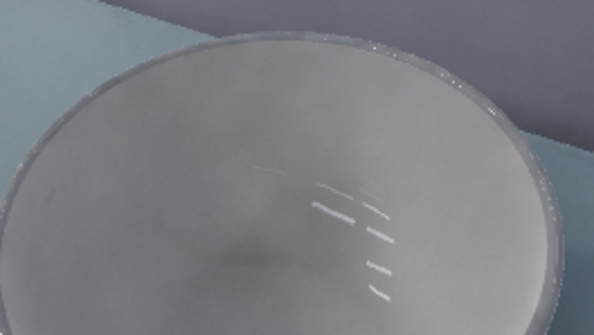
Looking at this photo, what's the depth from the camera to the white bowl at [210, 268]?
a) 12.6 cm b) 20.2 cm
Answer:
b)
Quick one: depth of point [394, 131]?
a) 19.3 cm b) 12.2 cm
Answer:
a)
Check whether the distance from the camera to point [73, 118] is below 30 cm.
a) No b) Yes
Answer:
b)
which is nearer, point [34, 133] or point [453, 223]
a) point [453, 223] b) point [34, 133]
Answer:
a)
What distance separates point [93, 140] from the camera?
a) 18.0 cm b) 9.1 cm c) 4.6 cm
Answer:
a)
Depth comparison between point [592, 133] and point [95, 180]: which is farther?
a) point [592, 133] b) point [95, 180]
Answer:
a)
